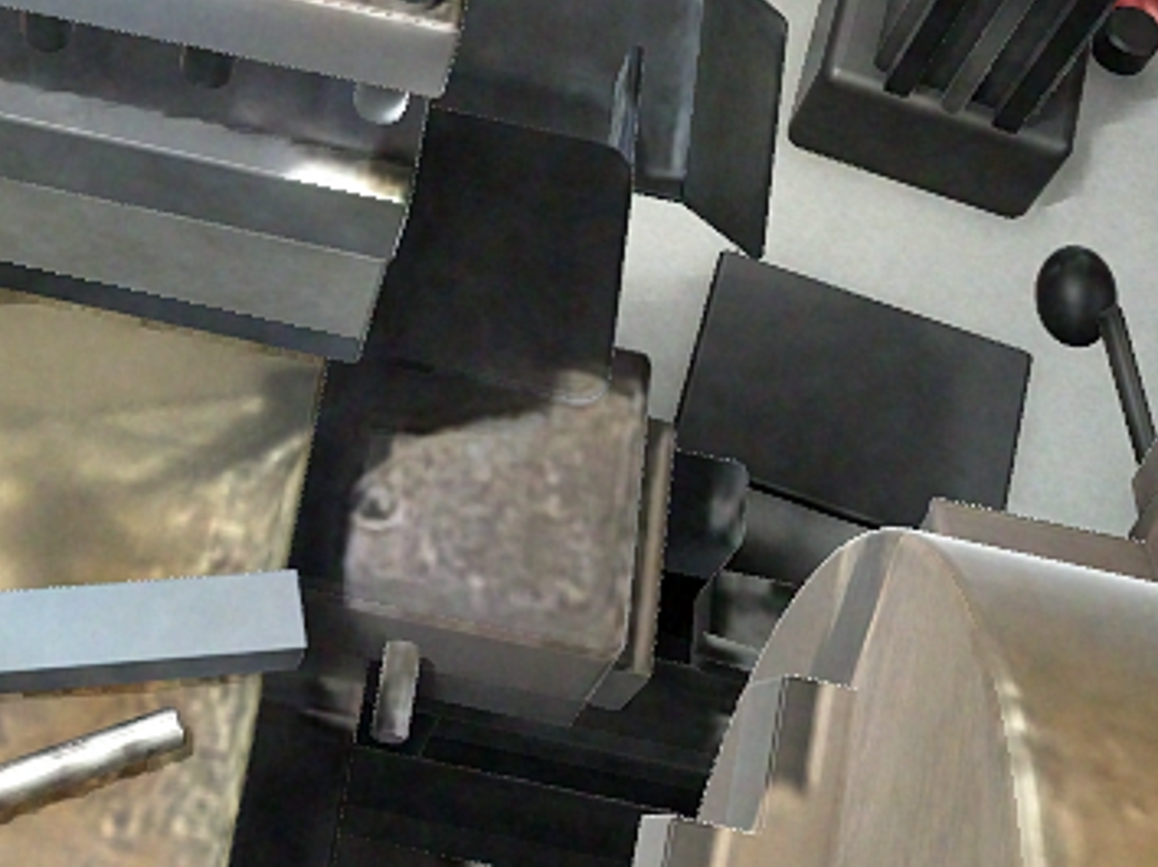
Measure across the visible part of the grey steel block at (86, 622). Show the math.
Physical size ≈ 2.4 cm
Edges: (84, 586), (91, 686)
Apparent size = √((91 - 84)² + (686 - 586)²) = 100 px
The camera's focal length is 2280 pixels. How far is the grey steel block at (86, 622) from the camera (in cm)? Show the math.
Depth = focal length × physical size / apparent size = 2280 × 2.4 / 100 = 54.7 cm
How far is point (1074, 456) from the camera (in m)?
1.37
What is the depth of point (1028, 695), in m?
0.34
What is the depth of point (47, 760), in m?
0.53
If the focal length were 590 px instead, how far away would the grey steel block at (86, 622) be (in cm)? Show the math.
Depth = focal length × physical size / apparent size = 590 × 2.4 / 100 = 14.2 cm
